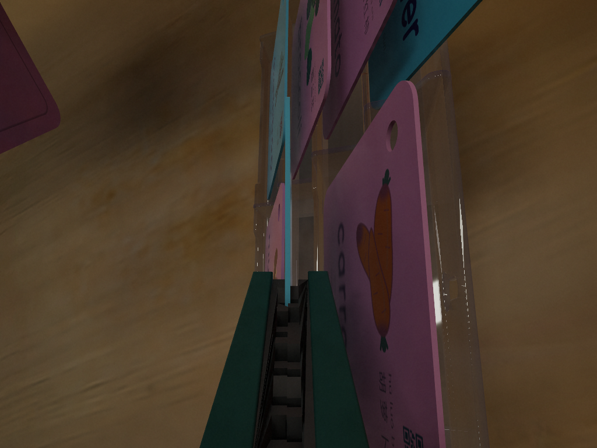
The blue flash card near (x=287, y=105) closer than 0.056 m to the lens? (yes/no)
no
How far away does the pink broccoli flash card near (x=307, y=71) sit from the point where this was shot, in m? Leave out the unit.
0.149
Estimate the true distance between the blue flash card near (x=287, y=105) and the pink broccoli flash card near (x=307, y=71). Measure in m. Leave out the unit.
0.073
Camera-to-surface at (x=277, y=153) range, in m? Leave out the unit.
0.163
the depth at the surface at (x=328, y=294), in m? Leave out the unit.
0.074
